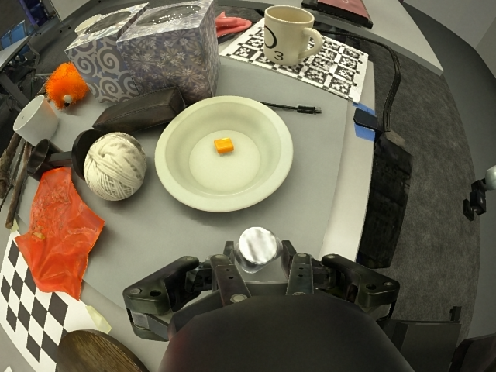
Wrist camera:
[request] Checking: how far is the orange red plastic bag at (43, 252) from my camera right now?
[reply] 8.0 inches
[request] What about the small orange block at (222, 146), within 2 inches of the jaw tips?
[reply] No
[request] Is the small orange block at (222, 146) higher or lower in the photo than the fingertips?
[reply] Higher
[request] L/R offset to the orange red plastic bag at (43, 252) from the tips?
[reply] 12.1 inches to the left
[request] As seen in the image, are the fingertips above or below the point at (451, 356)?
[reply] Above
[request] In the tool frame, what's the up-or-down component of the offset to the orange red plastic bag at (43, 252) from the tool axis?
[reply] 1.6 inches down
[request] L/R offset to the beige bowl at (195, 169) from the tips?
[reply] 2.9 inches to the left
